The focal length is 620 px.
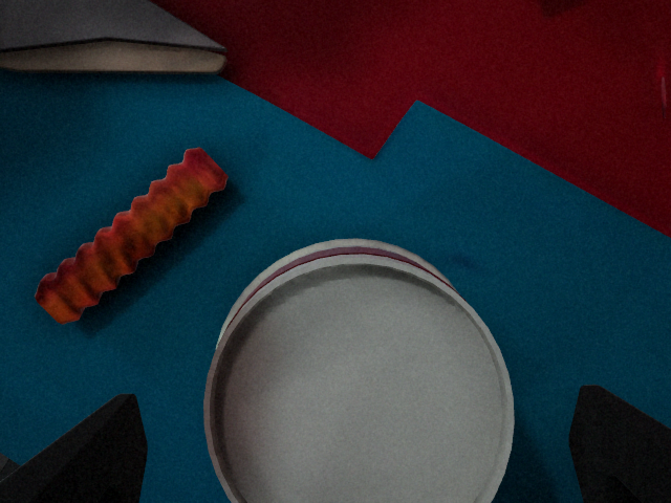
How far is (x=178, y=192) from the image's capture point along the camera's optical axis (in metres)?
0.171

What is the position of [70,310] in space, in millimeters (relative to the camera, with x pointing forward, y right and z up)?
(171, -73, -16)

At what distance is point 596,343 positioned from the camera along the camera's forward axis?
0.587ft

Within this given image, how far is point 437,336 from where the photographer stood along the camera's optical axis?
0.107 metres

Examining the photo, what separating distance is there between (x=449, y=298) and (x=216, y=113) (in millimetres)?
108

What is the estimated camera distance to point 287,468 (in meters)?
0.106

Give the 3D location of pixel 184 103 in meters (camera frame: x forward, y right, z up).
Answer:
(0.187, -0.046, 0.045)

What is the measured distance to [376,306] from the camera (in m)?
0.108

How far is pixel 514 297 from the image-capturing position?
180 mm

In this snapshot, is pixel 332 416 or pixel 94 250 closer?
pixel 332 416

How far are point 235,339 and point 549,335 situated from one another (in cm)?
10.7

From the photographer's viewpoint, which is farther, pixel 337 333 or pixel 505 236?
pixel 505 236

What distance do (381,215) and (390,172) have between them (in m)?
0.013

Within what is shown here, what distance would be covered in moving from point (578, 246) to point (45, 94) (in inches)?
6.52

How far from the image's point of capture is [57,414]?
17.8cm

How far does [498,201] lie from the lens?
18.3cm

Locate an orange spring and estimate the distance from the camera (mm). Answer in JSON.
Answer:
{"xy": [120, 242], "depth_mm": 169}
